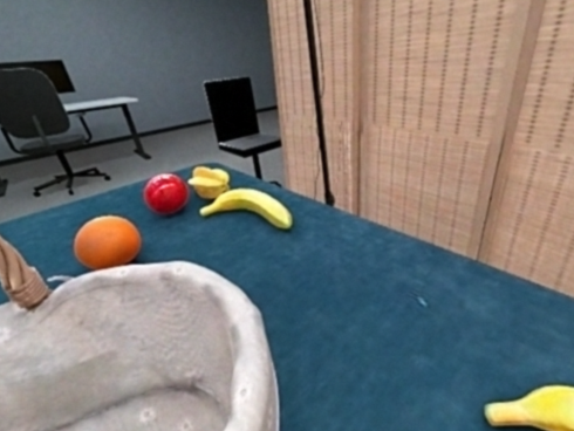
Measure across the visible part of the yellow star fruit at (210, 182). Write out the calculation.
True size ≈ 8.0 cm
Opposite edges: (188, 182), (226, 182)
Size in the image = 226 - 188 = 38 px
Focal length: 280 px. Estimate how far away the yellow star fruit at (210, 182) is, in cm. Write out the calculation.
Distance = focal length * true size / size in the image = 280 * 8.0 / 38 = 58.9 cm
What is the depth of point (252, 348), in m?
0.139
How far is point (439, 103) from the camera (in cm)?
87.4
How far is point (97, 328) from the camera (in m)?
0.192
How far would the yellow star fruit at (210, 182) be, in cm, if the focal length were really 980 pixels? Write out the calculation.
Distance = focal length * true size / size in the image = 980 * 8.0 / 38 = 206.3 cm
